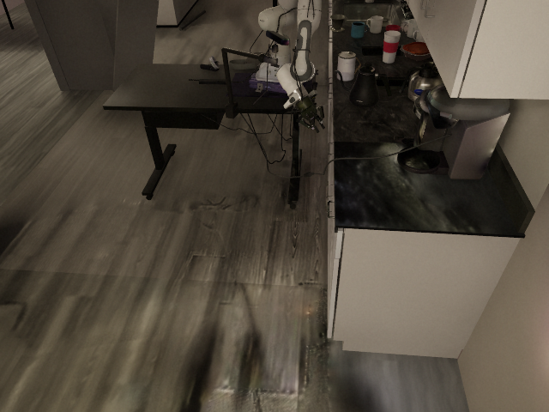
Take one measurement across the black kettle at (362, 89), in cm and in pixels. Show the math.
True size: about 15.5 cm
Edges: (361, 107), (363, 73)
Apparent size = sqrt((363 - 361)^2 + (107 - 73)^2) = 34 px
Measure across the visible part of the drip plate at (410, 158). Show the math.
True size: about 15.3 cm
Edges: (399, 153), (438, 163)
Apparent size = sqrt((438 - 399)^2 + (163 - 153)^2) = 40 px
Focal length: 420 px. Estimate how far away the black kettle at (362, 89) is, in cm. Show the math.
Depth = focal length * true size / apparent size = 420 * 15.5 / 34 = 191.5 cm
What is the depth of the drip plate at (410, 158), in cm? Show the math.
Depth = focal length * true size / apparent size = 420 * 15.3 / 40 = 160.7 cm
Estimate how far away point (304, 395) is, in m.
1.868
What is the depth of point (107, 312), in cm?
223.0
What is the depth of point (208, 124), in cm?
248.1
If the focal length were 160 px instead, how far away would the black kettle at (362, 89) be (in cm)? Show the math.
Depth = focal length * true size / apparent size = 160 * 15.5 / 34 = 72.9 cm
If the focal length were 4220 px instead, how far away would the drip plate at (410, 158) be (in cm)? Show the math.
Depth = focal length * true size / apparent size = 4220 * 15.3 / 40 = 1614.2 cm
